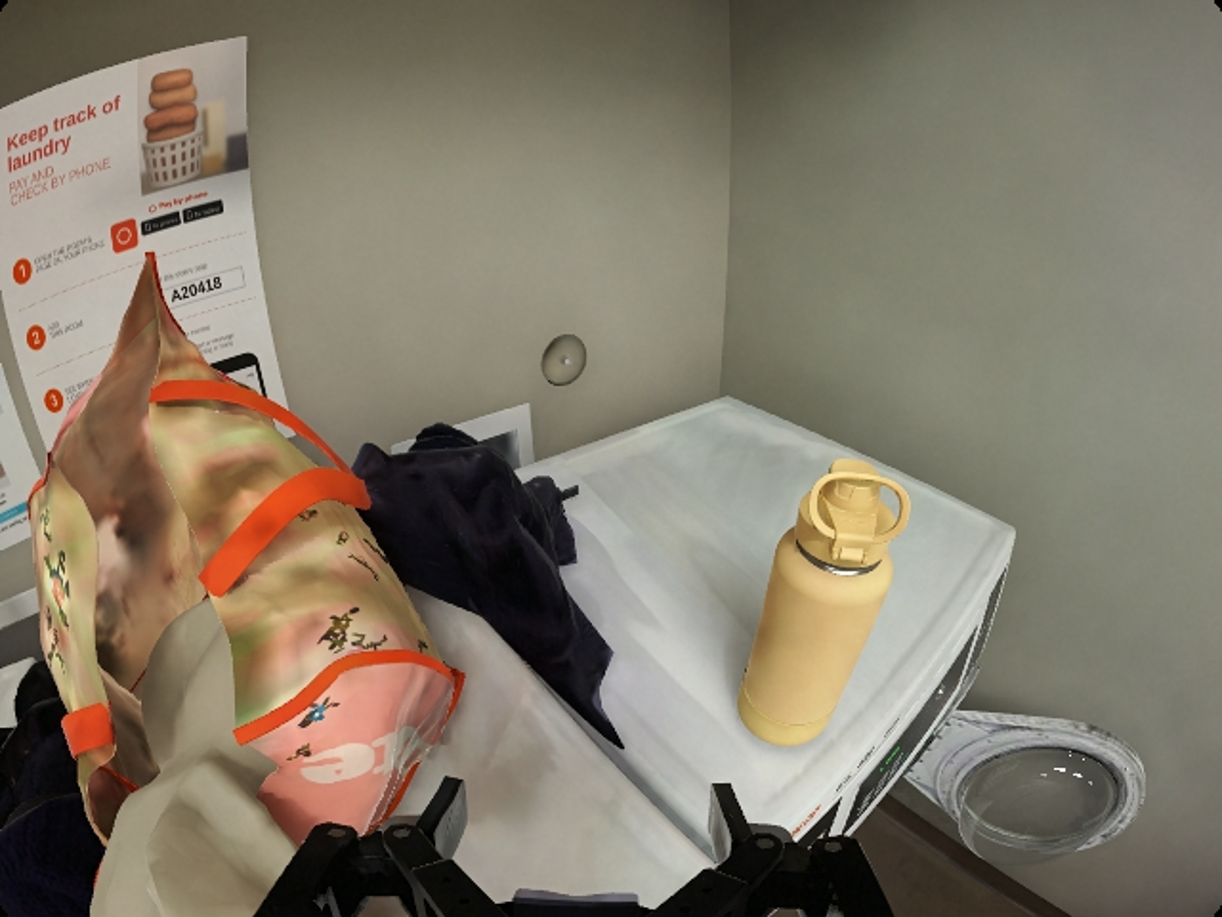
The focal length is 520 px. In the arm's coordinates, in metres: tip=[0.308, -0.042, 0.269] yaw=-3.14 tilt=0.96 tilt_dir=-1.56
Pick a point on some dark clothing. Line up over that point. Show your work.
Dark clothing: at (442, 524)
Spot straight below the gripper: (604, 909)
Offset right in the picture ≈ -0.176 m
Offset up in the picture ≈ 0.350 m
Picture right, in the arm's axes = (cos(yaw), sin(yaw)) = (cos(-3.14), sin(-3.14)) = (-1.000, -0.002)
Picture up, in the arm's axes = (-sin(yaw), cos(yaw)) = (0.002, -1.000)
Move = offset right · picture right + offset up · picture up = -0.176 · (-1.000, -0.002) + 0.350 · (0.002, -1.000) = (0.177, -0.350) m
Goal = tip + move = (0.308, -0.042) + (0.177, -0.350) = (0.485, -0.392) m
Length of the move = √(0.177² + (-0.350)²) = 0.392 m
Lined up to begin with (within 0.02 m)? 0.392 ≥ 0.02, so no
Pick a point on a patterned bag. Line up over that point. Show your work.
Patterned bag: at (203, 465)
Spot straight below the gripper: (604, 909)
Offset right in the picture ≈ -0.345 m
Offset up in the picture ≈ 0.221 m
Picture right, in the arm's axes = (cos(yaw), sin(yaw)) = (cos(-3.14), sin(-3.14)) = (-1.000, -0.002)
Picture up, in the arm's axes = (-sin(yaw), cos(yaw)) = (0.002, -1.000)
Move = offset right · picture right + offset up · picture up = -0.345 · (-1.000, -0.002) + 0.221 · (0.002, -1.000) = (0.345, -0.220) m
Goal = tip + move = (0.308, -0.042) + (0.345, -0.220) = (0.653, -0.262) m
Length of the move = √(0.345² + (-0.220)²) = 0.409 m
Lined up to begin with (within 0.02 m)? 0.409 ≥ 0.02, so no
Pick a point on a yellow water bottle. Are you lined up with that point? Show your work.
Yellow water bottle: at (802, 616)
Spot straight below the gripper: (604, 909)
Offset right in the picture ≈ 0.139 m
Offset up in the picture ≈ 0.150 m
Picture right, in the arm's axes = (cos(yaw), sin(yaw)) = (cos(-3.14), sin(-3.14)) = (-1.000, -0.002)
Picture up, in the arm's axes = (-sin(yaw), cos(yaw)) = (0.002, -1.000)
Move = offset right · picture right + offset up · picture up = 0.139 · (-1.000, -0.002) + 0.150 · (0.002, -1.000) = (-0.139, -0.150) m
Goal = tip + move = (0.308, -0.042) + (-0.139, -0.150) = (0.169, -0.192) m
Length of the move = √((-0.139)² + (-0.150)²) = 0.205 m
Lined up (within 0.02 m)? 0.205 ≥ 0.02, so no
